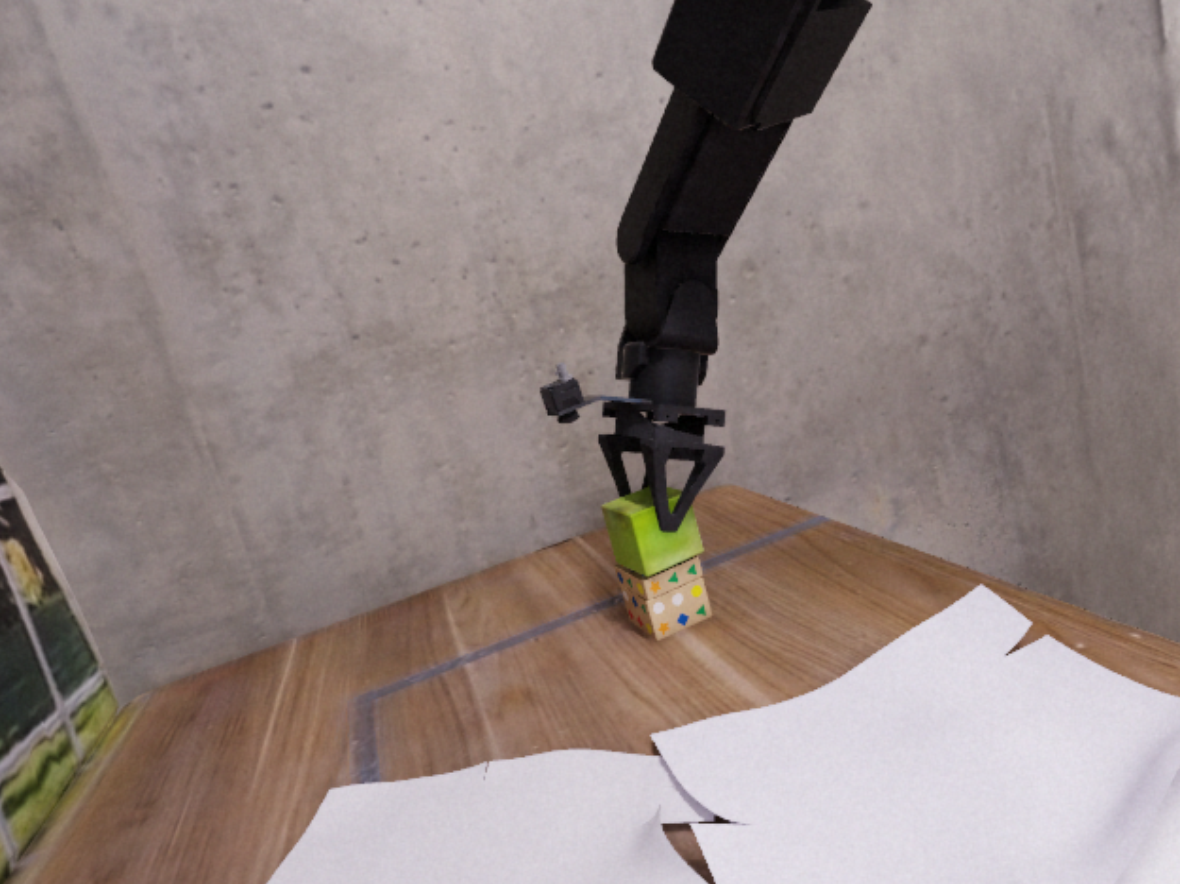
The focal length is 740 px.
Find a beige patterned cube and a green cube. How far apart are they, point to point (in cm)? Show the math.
Beige patterned cube: pixel (676, 611), depth ~ 61.5 cm
Green cube: pixel (639, 526), depth ~ 59.0 cm
Offset across the image ~ 8.0 cm
Depth offset = 61.5 - 59.0 = 2.5 cm
Total distance = sqrt(offset across the image**2 + depth offset**2) = sqrt(8.0**2 + 2.5**2) = 8.4 cm
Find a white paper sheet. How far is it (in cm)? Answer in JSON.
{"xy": [927, 796], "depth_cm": 36.6}
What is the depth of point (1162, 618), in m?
1.233
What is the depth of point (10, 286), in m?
0.745
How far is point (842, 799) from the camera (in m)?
0.383
